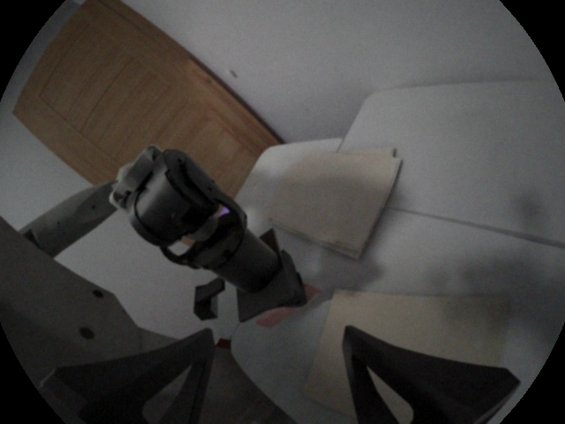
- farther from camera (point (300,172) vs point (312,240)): Point (300,172).
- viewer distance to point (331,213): 384 mm.
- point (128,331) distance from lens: 278 mm.
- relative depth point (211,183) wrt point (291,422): -275 mm.
